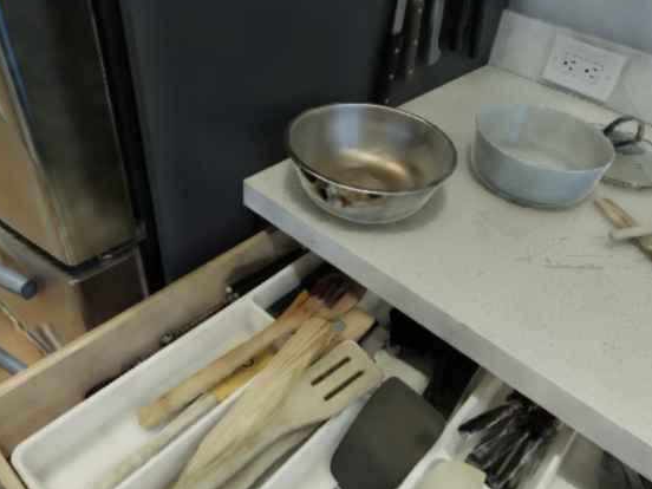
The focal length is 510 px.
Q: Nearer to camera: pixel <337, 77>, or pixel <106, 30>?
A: pixel <106, 30>
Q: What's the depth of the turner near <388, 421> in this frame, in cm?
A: 52.0
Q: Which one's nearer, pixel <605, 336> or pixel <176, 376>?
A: pixel <605, 336>
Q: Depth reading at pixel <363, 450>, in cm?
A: 51.7
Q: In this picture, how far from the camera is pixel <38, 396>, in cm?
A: 51.0
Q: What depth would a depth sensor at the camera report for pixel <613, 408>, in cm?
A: 42.5
